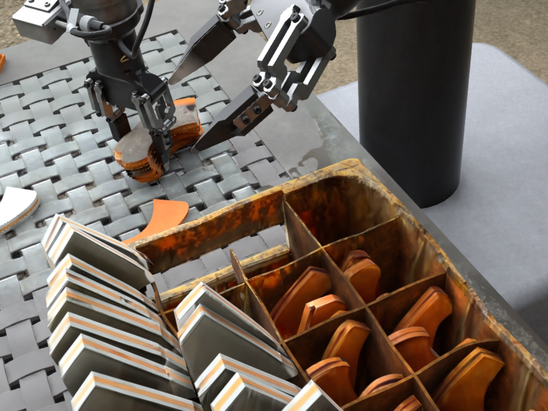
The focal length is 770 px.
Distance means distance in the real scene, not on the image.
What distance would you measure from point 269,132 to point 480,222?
280 millimetres

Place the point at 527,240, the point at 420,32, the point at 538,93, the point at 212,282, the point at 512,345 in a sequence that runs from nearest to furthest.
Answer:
the point at 512,345
the point at 212,282
the point at 420,32
the point at 527,240
the point at 538,93

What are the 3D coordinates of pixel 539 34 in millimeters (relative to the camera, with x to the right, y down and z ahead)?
(584, -376, 1702)

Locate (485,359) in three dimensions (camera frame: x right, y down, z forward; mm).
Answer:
(148, 108, 540)

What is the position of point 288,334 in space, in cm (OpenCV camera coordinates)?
(1.2, 10.8, 64.6)

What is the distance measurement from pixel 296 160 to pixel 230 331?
41.7cm

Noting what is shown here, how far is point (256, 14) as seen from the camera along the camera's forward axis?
0.53 meters

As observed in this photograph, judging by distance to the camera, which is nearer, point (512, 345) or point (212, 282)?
point (512, 345)

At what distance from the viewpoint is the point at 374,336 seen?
57.9cm

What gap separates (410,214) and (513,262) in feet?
1.05

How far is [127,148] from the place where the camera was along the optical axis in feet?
2.81

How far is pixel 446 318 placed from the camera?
0.62 metres

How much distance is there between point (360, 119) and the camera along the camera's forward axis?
94.4cm

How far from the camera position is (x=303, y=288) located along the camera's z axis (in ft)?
2.04

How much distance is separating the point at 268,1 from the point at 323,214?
23.2 centimetres

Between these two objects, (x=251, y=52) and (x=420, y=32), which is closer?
(x=420, y=32)

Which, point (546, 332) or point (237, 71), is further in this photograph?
point (237, 71)

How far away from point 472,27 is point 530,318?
0.34m

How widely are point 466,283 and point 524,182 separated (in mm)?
462

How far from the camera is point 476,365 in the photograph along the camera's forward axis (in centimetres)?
54.0

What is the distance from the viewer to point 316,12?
48.6 cm

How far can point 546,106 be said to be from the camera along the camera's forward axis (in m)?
1.10

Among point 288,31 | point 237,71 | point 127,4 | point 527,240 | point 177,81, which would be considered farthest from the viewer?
point 237,71
